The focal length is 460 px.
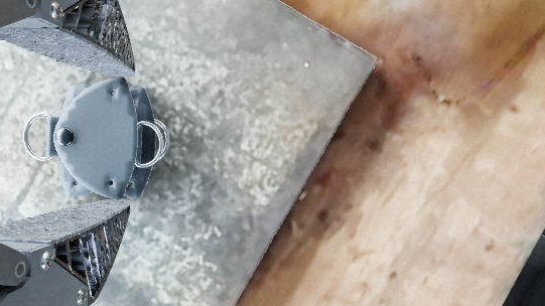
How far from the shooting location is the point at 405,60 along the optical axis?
23.3 cm

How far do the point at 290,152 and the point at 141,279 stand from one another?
96 mm

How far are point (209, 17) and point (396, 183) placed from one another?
0.413 ft

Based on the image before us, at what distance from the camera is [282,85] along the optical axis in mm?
221

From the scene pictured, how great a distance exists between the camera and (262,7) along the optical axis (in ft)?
0.72

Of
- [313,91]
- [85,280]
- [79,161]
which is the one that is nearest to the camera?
[85,280]

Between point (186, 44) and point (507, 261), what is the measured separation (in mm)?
193

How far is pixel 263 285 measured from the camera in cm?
23.8

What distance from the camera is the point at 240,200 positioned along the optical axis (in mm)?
223

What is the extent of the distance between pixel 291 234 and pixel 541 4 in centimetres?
17.2

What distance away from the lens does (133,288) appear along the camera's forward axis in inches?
8.87

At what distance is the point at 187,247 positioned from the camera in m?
0.22

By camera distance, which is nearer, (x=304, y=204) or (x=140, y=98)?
(x=140, y=98)

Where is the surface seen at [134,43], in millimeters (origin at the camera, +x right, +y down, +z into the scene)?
(-68, -54, 223)

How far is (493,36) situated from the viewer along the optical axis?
231 mm

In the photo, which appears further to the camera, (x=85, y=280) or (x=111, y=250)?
(x=111, y=250)

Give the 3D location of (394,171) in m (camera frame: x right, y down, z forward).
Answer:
(0.062, 0.009, 0.234)
